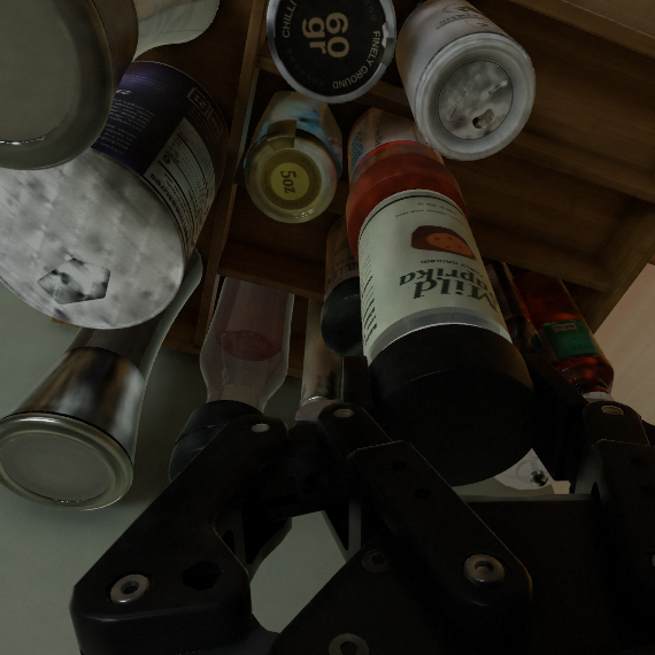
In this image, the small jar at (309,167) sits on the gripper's left.
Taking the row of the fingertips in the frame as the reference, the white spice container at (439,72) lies above it.
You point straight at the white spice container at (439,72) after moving 1 cm to the right and 9 cm up.
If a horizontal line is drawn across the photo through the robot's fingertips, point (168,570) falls below it.
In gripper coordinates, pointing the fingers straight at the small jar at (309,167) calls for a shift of 4 cm to the left and 6 cm up.
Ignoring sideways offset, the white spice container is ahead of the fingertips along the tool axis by 9 cm.
